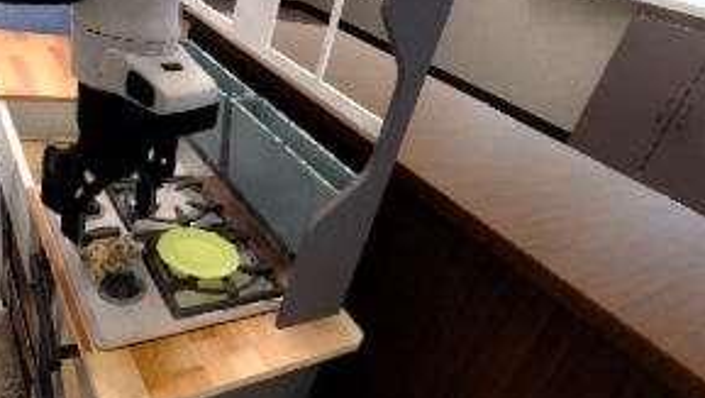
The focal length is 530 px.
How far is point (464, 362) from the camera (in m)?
0.650
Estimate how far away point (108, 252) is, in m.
0.553
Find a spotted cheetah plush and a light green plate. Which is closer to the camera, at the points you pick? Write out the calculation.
Spotted cheetah plush: pixel (110, 262), depth ~ 55.3 cm
Light green plate: pixel (201, 245), depth ~ 61.4 cm
Compare the depths: 55.3 < 61.4
Closer to the camera: spotted cheetah plush
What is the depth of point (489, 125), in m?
0.965
